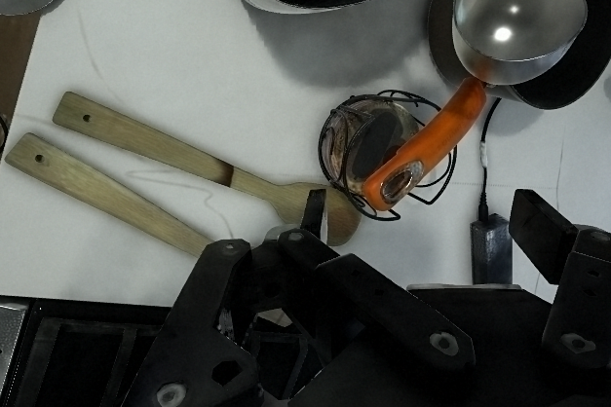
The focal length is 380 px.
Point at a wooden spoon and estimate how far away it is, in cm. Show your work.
Pixel: (183, 154)
Opposite edges: (62, 96), (357, 228)
Size in the image = sqrt((357 - 62)^2 + (228 - 96)^2) = 323 px
Real size ≈ 29.6 cm
Depth = focal length * real size / size in the image = 380 * 29.6 / 323 = 34.8 cm
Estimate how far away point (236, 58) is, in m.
0.340
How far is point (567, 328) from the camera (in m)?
0.076
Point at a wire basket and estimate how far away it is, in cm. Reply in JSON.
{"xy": [396, 214], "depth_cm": 36.4}
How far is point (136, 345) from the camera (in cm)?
39.6
